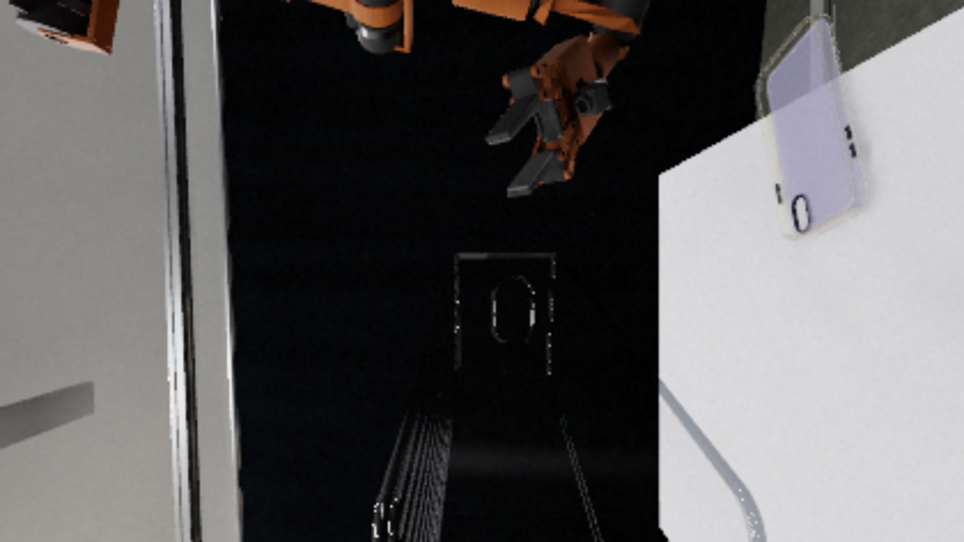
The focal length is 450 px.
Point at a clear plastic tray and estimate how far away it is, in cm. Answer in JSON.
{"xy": [604, 497], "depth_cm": 8.9}
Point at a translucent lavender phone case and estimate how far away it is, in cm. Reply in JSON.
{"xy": [813, 95], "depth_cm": 32.1}
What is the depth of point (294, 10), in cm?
152.4
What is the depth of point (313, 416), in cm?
159.9
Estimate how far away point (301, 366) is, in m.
1.583
